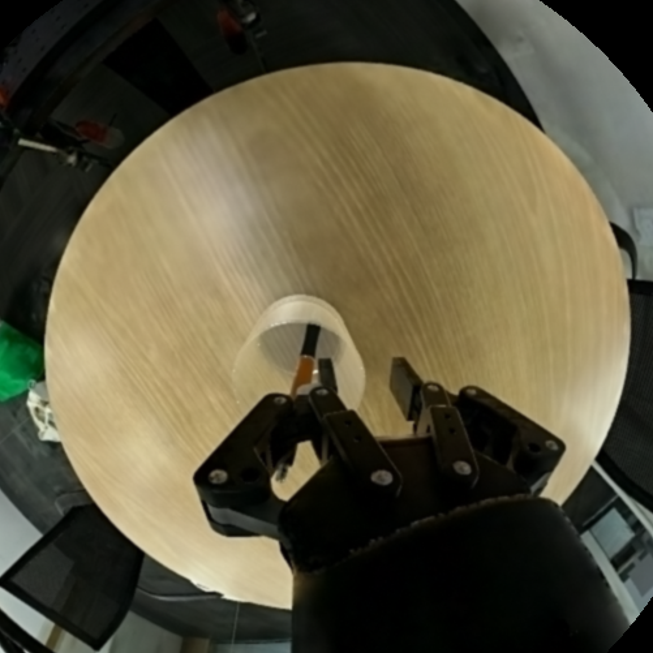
To center point (342, 138) on the gripper's axis, what sideways and vertical motion is required?
A) left 0.2cm, down 16.5cm
B) left 0.2cm, up 16.5cm
B)
How much more forward travel do the fingers need to be level with point (342, 138)?
A) 23.3cm
B) 5.8cm
C) 14.7cm
D) 9.3cm
D)
What direction, left or right, puts the gripper in line with point (398, 271)?
A) left
B) right
B)
Question for the scene: gripper goes 20cm ahead in its facing direction — is point (398, 271) still beyond it?
A) No
B) Yes
A)
Compute the lateral displacement of point (417, 254) from the center of the fingertips.
A) right 6.4cm
B) left 6.4cm
A)
If the hand keeps moving straight where it points, how far until the fingertips are level with point (417, 254)?
A) 4.2cm
B) 39.7cm
C) 8.9cm
D) 18.8cm
C)
